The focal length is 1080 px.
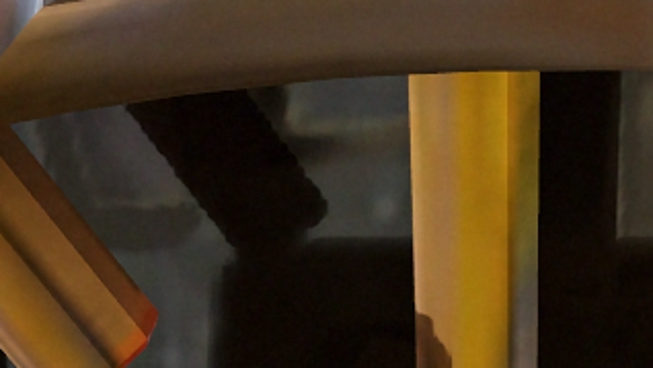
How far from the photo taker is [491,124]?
0.458 ft

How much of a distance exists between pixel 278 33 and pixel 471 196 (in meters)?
0.053

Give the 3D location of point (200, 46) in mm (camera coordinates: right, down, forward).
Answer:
(-11, -12, 97)

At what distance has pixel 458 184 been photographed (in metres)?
0.142

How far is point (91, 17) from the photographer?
0.091 meters

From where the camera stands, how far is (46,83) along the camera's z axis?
0.093 meters

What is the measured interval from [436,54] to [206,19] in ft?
0.068

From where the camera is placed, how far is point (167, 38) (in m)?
0.095

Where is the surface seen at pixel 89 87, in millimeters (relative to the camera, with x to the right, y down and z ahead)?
(-20, -8, 95)

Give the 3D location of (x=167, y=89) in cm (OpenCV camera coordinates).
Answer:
(-1.4, -0.8, 9.8)

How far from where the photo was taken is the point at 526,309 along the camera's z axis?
0.151m

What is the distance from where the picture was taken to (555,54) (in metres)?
0.097

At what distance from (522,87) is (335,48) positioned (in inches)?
1.90

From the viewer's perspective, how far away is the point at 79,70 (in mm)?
94

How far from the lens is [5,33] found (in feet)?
0.294
